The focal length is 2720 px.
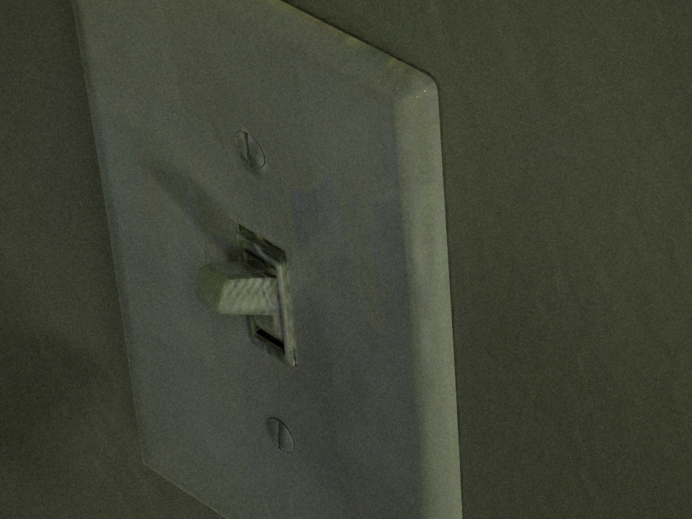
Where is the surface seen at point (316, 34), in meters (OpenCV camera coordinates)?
(-0.004, -0.033, 0.399)

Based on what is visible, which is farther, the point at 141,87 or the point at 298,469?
the point at 298,469

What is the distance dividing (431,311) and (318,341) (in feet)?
0.117

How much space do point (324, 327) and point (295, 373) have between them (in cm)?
1.8

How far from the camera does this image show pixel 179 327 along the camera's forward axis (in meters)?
0.473

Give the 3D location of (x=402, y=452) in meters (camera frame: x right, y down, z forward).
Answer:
(0.009, 0.031, 0.438)

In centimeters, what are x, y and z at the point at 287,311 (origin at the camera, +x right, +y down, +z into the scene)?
(-1.0, 0.8, 44.5)

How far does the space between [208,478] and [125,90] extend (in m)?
0.083

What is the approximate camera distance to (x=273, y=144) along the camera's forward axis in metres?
0.422

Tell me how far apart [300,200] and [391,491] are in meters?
0.054

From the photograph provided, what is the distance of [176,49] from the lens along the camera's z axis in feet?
1.399

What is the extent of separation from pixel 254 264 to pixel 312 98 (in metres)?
0.048

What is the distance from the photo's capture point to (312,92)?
1.325 ft

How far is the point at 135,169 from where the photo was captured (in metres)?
0.455

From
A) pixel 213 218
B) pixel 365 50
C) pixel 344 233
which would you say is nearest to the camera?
pixel 365 50

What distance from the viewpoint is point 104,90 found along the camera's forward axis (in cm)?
44.8

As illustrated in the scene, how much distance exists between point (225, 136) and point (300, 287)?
2.8 cm

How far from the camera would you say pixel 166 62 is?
43.1cm

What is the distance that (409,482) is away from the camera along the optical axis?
17.36 inches

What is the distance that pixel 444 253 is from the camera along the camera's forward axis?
1.333 ft

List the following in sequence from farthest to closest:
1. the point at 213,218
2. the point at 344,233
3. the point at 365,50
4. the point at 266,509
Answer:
the point at 266,509 → the point at 213,218 → the point at 344,233 → the point at 365,50

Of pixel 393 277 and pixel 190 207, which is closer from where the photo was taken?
pixel 393 277

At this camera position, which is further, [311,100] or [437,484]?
[437,484]
